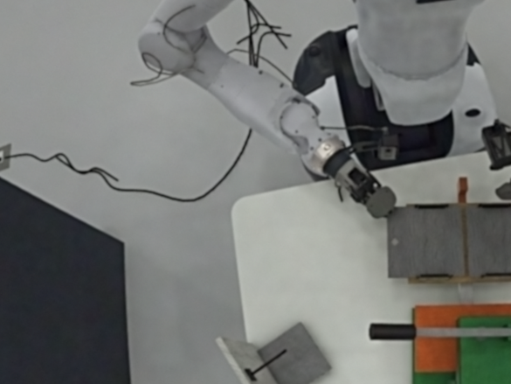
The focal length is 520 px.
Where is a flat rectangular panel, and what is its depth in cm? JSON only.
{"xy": [436, 236], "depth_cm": 94.4}
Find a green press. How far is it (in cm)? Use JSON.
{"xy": [471, 338], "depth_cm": 79.3}
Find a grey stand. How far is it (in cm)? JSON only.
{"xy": [289, 364], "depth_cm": 98.9}
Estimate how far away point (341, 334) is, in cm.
100.9
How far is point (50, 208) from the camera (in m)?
1.41
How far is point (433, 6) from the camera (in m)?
0.73
